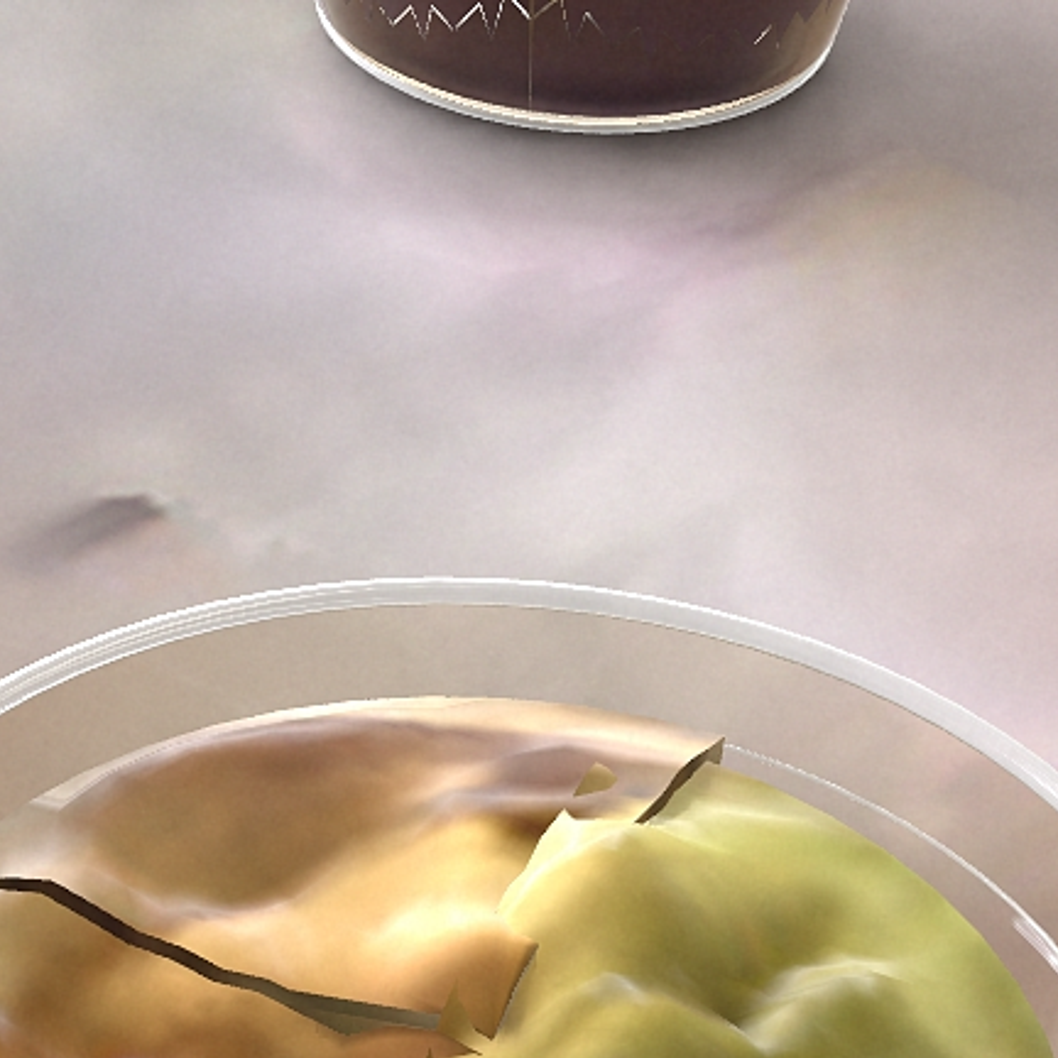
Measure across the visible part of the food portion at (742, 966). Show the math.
True size ≈ 5.7 cm
Edge pixels: (502, 917), (1043, 1029)
Size in the image = √((1043 − 502)² + (1029 − 917)²) = 552 px
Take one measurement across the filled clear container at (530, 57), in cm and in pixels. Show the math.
True size ≈ 8.3 cm
Edge pixels: (357, 66), (820, 66)
Size in the image = 820 − 357 = 463 px
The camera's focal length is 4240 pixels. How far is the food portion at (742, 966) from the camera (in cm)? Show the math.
Distance from the camera = focal length × true size / size in the image = 4240 × 5.7 / 552 = 43.8 cm
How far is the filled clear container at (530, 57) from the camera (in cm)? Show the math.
Distance from the camera = focal length × true size / size in the image = 4240 × 8.3 / 463 = 76.0 cm
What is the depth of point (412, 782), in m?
0.461
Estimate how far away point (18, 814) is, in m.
0.455
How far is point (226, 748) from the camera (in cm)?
46.0
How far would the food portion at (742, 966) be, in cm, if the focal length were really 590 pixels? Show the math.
Distance from the camera = focal length × true size / size in the image = 590 × 5.7 / 552 = 6.1 cm
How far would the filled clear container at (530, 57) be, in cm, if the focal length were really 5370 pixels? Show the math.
Distance from the camera = focal length × true size / size in the image = 5370 × 8.3 / 463 = 96.3 cm
